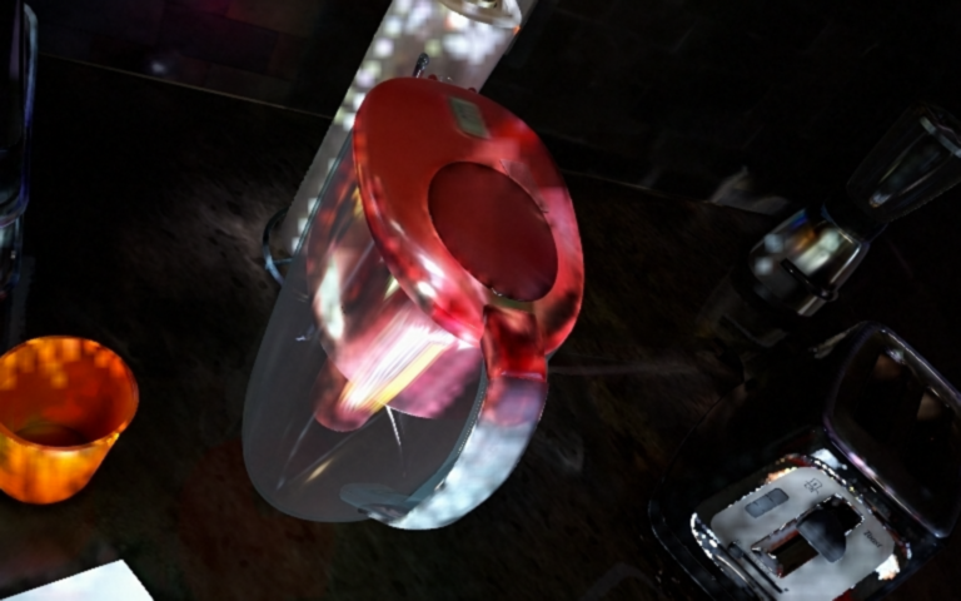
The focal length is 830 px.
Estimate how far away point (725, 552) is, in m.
0.68
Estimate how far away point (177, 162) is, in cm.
72.9
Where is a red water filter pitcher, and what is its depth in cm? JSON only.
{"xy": [406, 420], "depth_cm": 45.3}
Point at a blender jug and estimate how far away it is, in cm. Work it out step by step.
Position in the image: (902, 168)
Opposite edges: (880, 140), (943, 192)
Apparent size = sqrt((943 - 880)^2 + (192 - 140)^2) = 82 px
True size: about 9.0 cm
Depth = focal length * true size / apparent size = 830 * 9.0 / 82 = 91.1 cm
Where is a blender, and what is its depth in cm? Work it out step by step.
Position in the image: (797, 287)
Opposite edges: (765, 300), (858, 207)
Apparent size = sqrt((858 - 765)^2 + (300 - 207)^2) = 132 px
True size: about 15.7 cm
Depth = focal length * true size / apparent size = 830 * 15.7 / 132 = 98.7 cm
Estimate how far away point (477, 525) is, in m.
0.64
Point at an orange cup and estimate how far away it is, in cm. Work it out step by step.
Position in the image: (74, 413)
Opposite edges: (69, 335), (69, 497)
Apparent size = 497 - 335 = 162 px
True size: about 10.0 cm
Depth = focal length * true size / apparent size = 830 * 10.0 / 162 = 51.2 cm
